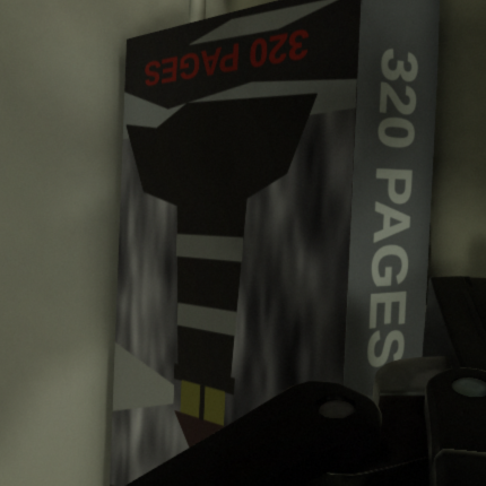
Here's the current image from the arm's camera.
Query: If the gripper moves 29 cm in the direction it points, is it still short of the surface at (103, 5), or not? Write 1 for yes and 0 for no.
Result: 0
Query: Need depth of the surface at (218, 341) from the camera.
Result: ~25.2 cm
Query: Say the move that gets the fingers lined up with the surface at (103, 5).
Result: 8.5 cm left, 3.7 cm up
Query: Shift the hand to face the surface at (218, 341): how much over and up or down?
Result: 4.6 cm left, 3.9 cm down
